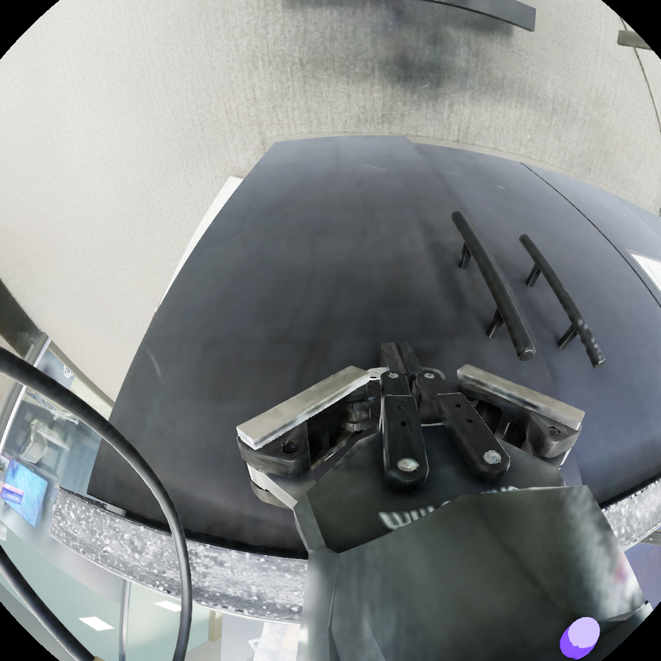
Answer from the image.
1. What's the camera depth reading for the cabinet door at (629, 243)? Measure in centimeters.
33.1 centimetres.
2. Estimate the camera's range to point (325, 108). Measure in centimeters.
60.0 centimetres.
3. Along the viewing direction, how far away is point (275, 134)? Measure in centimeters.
65.6 centimetres.
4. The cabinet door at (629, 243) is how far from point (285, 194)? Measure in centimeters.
62.0 centimetres.
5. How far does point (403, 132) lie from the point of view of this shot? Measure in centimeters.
63.7 centimetres.
